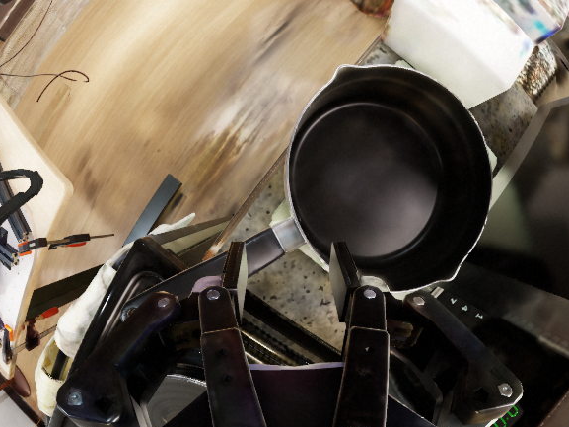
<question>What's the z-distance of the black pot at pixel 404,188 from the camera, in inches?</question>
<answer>12.0</answer>
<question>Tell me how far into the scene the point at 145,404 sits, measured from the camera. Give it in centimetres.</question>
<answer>7.2</answer>
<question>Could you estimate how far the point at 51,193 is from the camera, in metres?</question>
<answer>0.383</answer>
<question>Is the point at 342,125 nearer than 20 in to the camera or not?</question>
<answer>yes</answer>
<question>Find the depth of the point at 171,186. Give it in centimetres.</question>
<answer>108.4</answer>
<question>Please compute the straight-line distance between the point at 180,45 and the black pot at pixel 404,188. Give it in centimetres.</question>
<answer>131.7</answer>
